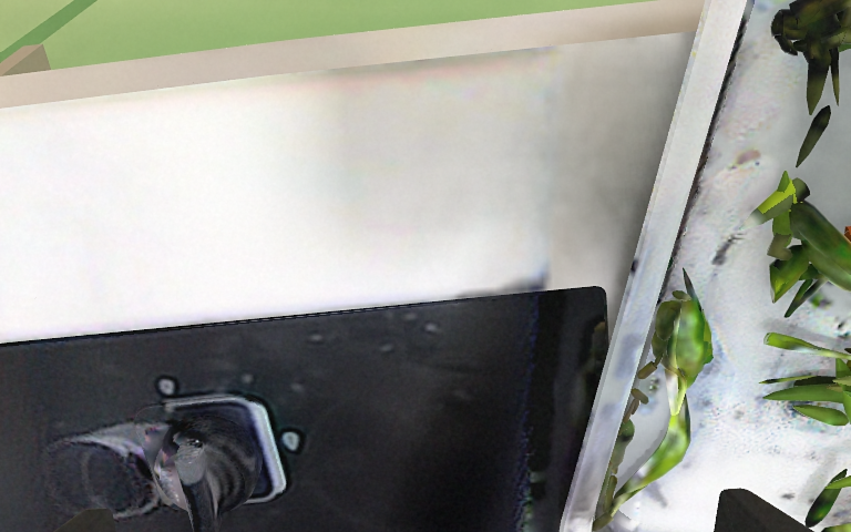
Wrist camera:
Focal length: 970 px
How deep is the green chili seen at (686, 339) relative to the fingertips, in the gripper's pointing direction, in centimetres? about 18.1 cm
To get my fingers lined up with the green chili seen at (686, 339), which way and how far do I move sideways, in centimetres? 9.1 cm to the right
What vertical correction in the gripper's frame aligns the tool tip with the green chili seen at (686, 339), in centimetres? 8.5 cm down
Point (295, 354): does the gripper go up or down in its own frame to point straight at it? down
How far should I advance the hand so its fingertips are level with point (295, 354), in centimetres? about 20.8 cm
